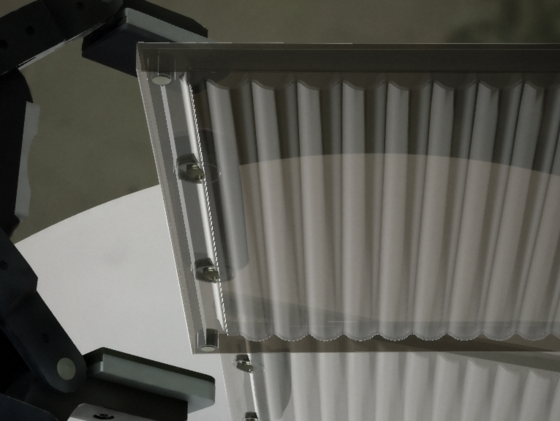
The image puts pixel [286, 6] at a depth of 2.26 m.
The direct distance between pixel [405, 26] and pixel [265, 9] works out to 0.15 m.
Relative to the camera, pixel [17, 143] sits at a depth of 0.51 m.
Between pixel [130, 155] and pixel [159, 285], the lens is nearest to pixel [159, 285].
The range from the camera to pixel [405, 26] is 2.25 m.
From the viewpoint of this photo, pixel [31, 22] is 0.52 m away.
